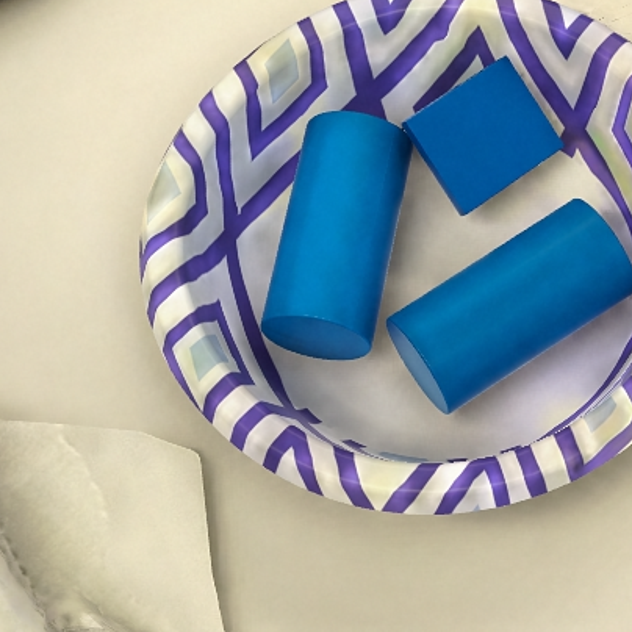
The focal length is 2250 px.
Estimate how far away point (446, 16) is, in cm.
60.6
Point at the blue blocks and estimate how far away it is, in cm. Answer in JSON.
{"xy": [471, 152], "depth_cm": 59.9}
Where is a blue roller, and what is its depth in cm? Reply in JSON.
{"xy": [340, 188], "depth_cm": 58.7}
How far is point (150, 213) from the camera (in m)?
0.581
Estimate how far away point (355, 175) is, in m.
0.589
